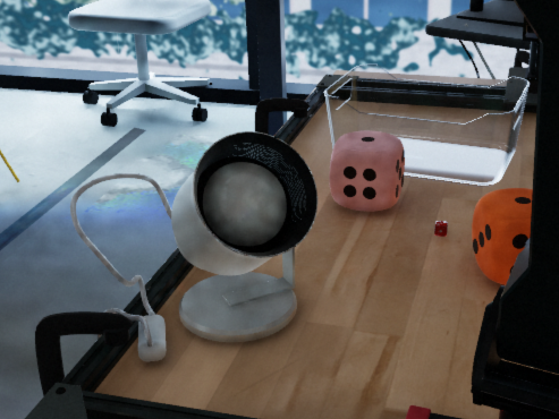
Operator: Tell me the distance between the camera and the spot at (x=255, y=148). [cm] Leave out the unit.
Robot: 75.3
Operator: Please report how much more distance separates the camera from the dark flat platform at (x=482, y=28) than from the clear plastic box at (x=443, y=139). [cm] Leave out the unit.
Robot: 95.5
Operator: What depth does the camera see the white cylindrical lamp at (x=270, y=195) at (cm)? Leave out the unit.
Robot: 73.5
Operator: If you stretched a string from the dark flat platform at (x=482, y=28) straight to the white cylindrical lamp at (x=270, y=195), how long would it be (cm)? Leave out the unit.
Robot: 143.1
